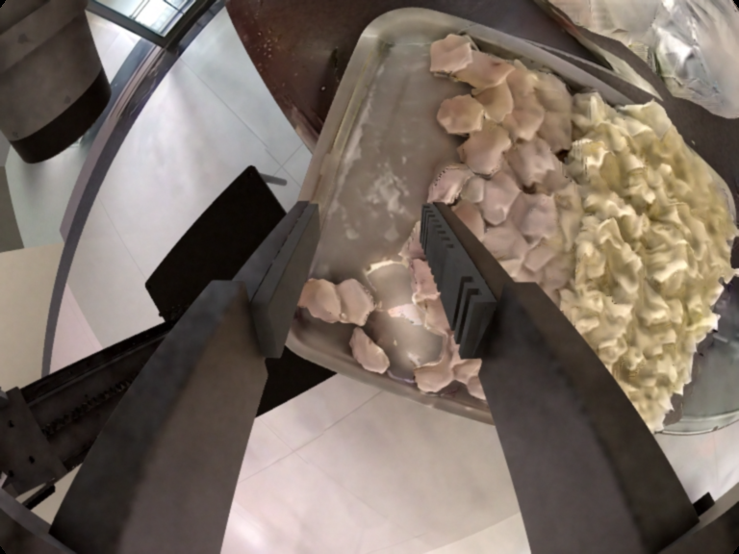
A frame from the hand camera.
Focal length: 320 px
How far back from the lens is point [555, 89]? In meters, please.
About 0.156 m.
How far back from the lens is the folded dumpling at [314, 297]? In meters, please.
About 0.208 m.
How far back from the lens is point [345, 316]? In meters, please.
About 0.201 m.
